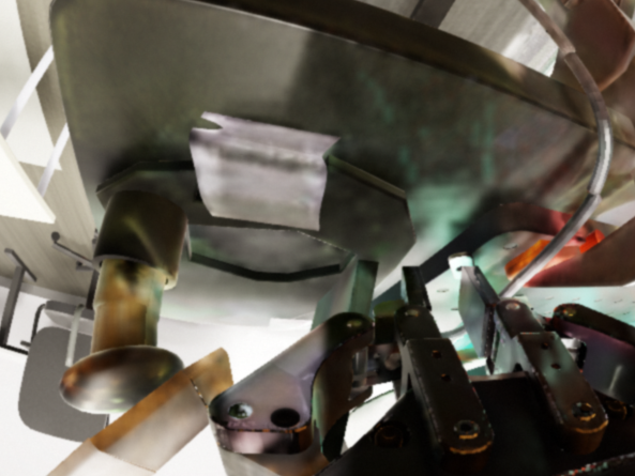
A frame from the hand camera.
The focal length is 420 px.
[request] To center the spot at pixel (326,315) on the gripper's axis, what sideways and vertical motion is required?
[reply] Left 4.9cm, then down 2.5cm
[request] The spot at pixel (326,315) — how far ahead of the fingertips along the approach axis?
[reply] 2.4cm
